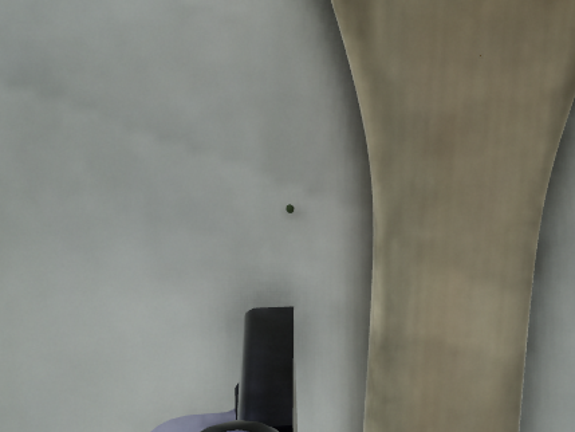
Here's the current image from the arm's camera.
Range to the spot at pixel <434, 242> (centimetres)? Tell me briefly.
Roughly 16.0 cm from the viewpoint.

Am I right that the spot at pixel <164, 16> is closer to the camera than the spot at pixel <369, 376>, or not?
yes

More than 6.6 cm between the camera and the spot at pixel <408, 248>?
yes

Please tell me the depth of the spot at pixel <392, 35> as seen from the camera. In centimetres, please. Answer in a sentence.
I'd say 14.4 cm.

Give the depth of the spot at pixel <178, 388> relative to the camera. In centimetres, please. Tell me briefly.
Roughly 17.9 cm.

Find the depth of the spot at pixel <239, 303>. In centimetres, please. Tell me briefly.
Somewhere near 17.2 cm.

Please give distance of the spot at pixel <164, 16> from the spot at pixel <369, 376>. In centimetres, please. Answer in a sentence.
My estimate is 6.2 cm.

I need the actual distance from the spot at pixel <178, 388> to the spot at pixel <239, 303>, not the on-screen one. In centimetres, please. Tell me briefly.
Best guess: 1.8 cm.

